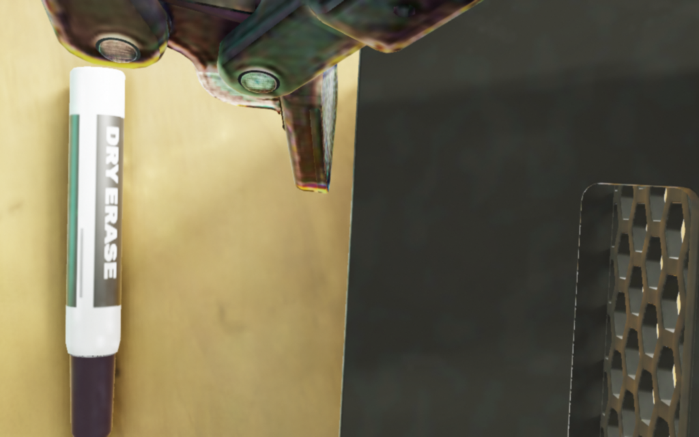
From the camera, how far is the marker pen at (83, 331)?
26.4 centimeters
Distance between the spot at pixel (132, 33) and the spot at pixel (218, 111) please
17.4 centimeters
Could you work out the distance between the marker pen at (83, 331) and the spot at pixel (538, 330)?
17.2 centimeters
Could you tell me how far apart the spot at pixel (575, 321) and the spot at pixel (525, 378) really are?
13.3 centimeters
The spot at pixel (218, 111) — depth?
27.8 centimeters
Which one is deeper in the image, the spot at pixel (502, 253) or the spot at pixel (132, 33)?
the spot at pixel (502, 253)
